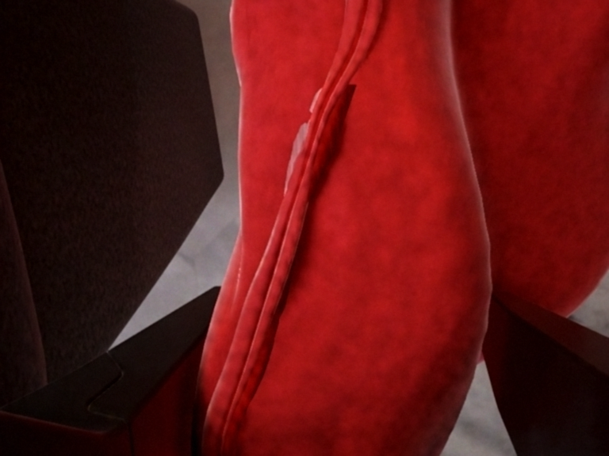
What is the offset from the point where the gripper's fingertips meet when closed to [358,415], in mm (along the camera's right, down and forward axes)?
(-3, 5, -44)

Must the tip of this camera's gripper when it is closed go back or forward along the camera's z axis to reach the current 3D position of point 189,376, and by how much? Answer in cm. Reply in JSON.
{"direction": "back", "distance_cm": 3.4}

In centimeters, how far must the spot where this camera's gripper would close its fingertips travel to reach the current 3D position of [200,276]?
54.6

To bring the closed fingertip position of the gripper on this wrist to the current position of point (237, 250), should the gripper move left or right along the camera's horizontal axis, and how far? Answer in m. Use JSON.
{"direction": "left", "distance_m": 0.018}

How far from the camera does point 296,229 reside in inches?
2.46

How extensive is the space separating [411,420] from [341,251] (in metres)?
0.02

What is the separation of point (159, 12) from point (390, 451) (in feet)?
1.24

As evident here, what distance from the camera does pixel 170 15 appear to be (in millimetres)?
415

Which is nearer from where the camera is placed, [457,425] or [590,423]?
[590,423]

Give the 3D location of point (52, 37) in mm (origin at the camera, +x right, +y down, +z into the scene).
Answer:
(-102, -77, 239)

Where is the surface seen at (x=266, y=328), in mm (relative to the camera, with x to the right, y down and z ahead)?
(-4, 12, 67)

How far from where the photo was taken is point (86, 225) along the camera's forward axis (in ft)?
0.81

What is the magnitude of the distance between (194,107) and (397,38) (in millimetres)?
396

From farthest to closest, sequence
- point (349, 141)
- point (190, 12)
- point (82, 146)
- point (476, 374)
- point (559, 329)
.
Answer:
1. point (476, 374)
2. point (190, 12)
3. point (82, 146)
4. point (559, 329)
5. point (349, 141)

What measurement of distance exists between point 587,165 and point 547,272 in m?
0.02

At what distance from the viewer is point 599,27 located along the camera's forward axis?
0.09 meters

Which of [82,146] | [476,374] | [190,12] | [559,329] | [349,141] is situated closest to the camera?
[349,141]

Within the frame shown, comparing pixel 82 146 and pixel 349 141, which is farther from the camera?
pixel 82 146

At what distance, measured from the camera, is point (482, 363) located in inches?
25.16

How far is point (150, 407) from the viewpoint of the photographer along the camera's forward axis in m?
0.07

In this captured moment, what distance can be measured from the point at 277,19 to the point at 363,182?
0.02m

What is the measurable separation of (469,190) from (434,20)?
0.072 feet

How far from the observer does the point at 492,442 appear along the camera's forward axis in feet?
2.16

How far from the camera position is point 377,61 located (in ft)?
0.21

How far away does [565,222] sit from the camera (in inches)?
4.24

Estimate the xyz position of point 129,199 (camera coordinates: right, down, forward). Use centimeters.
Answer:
(-8.7, -1.4, 29.3)

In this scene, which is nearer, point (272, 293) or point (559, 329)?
point (272, 293)
